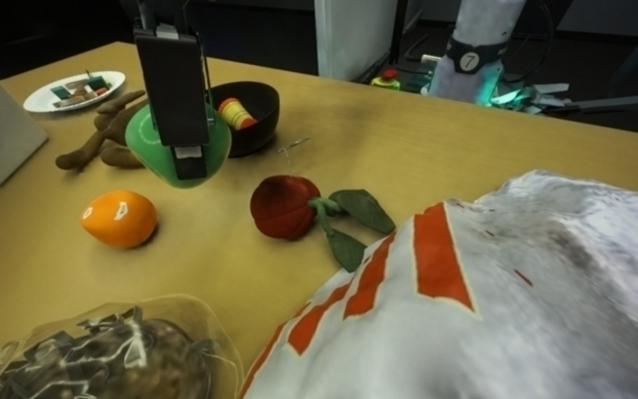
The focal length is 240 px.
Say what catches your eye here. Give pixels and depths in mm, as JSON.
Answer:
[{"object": "orange fruit", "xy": [101, 219], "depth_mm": 271}]

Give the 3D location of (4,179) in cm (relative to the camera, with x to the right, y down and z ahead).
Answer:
(-53.6, -3.5, 41.1)

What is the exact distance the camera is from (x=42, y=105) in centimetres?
58.6

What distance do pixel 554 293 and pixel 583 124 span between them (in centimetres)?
45.0

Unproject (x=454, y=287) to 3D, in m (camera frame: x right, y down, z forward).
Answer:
(0.083, 0.054, 0.148)

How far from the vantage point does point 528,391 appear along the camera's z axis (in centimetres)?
10.9

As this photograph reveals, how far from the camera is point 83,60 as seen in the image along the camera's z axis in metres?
0.81

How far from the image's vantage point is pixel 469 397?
0.11m

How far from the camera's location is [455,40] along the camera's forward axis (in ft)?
1.72

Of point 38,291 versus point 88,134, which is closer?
point 38,291

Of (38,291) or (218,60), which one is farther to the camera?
(218,60)

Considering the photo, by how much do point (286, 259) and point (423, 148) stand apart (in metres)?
0.29

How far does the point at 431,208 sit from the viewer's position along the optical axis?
239 mm

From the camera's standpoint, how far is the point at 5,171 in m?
0.41

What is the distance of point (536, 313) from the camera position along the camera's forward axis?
0.14m

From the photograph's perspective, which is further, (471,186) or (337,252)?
(471,186)

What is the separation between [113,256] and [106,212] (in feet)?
0.21

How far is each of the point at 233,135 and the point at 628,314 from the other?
41.6 cm
